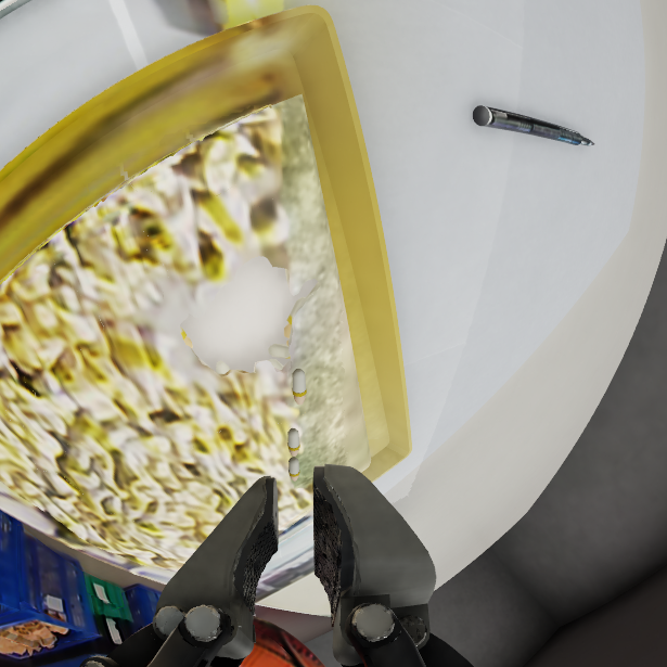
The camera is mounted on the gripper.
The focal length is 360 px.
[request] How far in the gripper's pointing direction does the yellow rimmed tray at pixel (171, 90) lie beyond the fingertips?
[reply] 3.8 cm
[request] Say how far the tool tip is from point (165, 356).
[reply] 6.0 cm
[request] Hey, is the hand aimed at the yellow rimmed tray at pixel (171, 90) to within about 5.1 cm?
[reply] no
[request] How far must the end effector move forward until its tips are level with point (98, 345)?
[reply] 1.9 cm
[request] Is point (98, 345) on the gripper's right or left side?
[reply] left
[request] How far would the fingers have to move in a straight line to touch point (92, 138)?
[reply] 11.6 cm
